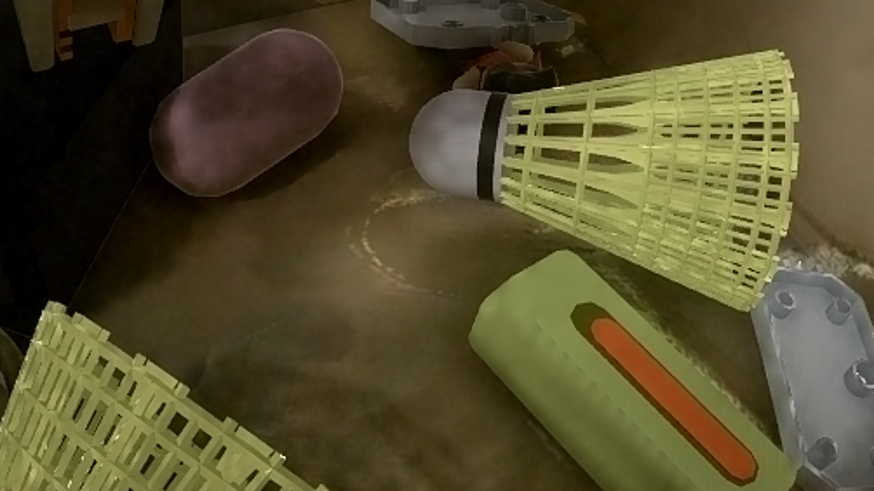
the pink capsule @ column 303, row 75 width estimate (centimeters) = 3
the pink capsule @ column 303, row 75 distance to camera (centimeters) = 17
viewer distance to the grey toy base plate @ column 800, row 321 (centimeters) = 16
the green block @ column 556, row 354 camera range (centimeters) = 13
